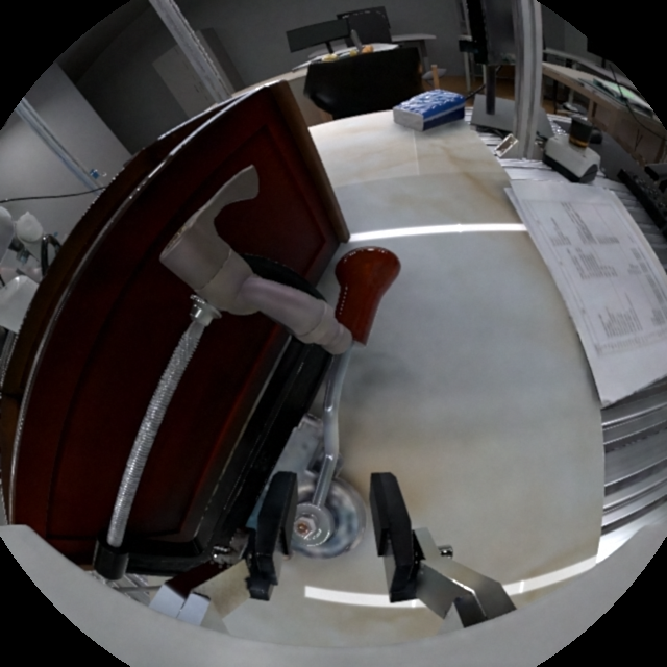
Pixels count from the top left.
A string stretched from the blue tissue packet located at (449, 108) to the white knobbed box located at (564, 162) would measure 238 mm.
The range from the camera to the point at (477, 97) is 403 mm.
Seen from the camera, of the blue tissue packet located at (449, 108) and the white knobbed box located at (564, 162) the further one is the blue tissue packet.
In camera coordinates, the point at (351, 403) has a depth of 230 mm.
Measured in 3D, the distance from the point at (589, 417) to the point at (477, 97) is 703 mm.
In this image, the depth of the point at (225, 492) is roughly 179 mm.
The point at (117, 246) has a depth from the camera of 106 mm.
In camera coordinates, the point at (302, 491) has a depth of 187 mm.
